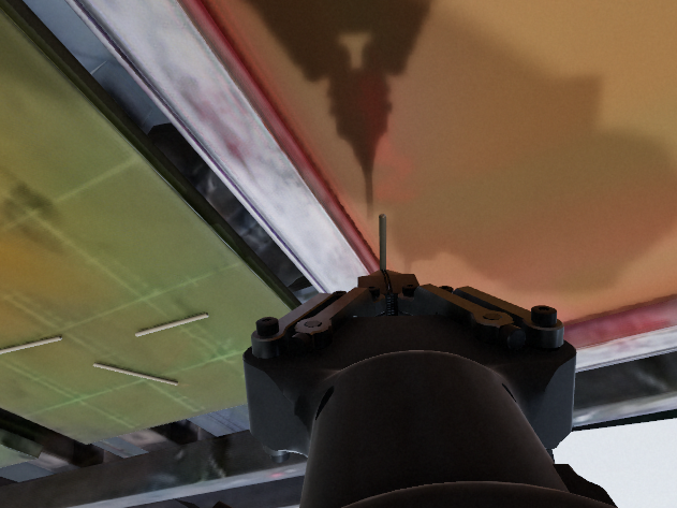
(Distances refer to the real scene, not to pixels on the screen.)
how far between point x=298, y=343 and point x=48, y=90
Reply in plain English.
Best guess: 0.205 metres.
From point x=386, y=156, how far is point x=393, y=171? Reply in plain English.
Straight line: 0.012 metres.
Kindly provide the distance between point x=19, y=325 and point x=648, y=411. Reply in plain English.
0.579 metres
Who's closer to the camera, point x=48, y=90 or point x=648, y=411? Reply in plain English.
Point x=48, y=90, by the look of it.
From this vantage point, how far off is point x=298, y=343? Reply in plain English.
I'd estimate 0.117 metres.
